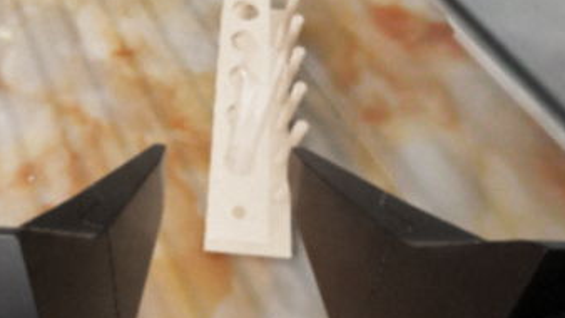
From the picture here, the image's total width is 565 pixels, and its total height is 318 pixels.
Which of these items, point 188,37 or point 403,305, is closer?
point 403,305

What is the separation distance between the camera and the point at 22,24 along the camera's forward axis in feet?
0.970

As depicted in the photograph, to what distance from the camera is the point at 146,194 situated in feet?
0.254

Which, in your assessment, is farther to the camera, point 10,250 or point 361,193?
point 361,193

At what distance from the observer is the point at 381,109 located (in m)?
0.347

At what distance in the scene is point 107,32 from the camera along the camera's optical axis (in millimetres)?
313

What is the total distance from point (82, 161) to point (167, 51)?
0.433 ft

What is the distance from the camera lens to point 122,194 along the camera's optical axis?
0.220ft

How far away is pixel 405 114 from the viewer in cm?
35.0

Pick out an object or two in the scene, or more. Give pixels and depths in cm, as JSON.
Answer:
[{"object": "test tube", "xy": [241, 144], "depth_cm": 17.1}]

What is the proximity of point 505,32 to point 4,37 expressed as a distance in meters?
0.480

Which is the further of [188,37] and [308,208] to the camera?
[188,37]

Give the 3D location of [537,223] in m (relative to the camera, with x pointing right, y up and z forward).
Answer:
(0.188, -0.047, 0.339)

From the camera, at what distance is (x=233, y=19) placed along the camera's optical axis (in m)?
0.245

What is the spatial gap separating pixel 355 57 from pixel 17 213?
330 mm

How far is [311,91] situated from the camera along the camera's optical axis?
33.8 cm

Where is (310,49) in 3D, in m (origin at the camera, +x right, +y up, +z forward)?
(0.022, 0.108, 0.354)

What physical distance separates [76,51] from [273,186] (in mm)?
226
